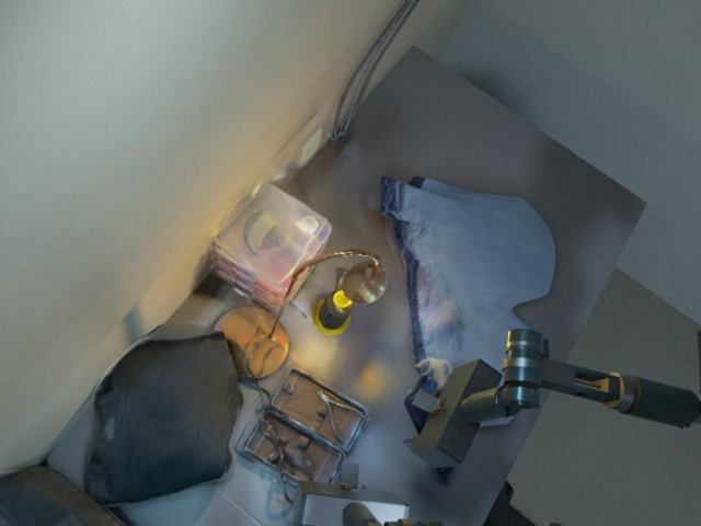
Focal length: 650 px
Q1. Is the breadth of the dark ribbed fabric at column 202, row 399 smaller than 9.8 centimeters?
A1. no

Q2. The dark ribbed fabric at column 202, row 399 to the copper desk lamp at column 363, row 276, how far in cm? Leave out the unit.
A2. 33.4

